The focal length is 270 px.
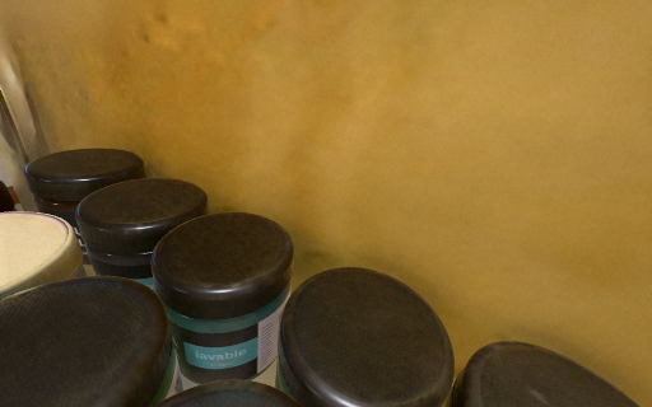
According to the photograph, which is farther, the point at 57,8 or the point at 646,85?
the point at 57,8

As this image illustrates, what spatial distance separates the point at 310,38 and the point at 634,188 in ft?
0.440

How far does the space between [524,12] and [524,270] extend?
95 mm

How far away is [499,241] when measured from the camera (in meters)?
0.114

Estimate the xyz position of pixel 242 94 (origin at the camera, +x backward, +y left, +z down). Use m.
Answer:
(-0.155, 0.048, -0.063)

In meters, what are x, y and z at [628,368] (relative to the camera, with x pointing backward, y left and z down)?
(-0.106, -0.120, 0.065)

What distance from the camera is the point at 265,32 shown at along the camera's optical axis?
134 mm

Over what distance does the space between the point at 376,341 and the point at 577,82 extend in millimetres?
110

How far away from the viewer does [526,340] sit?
123mm

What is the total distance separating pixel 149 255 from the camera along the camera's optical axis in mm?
150

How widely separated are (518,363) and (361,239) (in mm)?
82

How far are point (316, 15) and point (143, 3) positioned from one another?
0.129 metres

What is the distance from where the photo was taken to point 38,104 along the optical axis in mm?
310

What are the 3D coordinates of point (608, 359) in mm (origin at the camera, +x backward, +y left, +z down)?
(-109, -114, 63)

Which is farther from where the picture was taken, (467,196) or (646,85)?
(467,196)

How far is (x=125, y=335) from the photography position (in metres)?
0.089

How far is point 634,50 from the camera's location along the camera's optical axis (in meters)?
0.077

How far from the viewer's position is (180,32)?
0.532 feet

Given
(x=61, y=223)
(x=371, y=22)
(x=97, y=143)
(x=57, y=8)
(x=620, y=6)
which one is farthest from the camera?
(x=97, y=143)

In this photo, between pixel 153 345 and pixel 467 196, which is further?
pixel 467 196

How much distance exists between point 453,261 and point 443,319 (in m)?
0.037

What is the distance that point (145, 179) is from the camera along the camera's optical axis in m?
0.186

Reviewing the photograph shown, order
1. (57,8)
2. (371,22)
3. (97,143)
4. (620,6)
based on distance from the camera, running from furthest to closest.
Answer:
(97,143), (57,8), (371,22), (620,6)
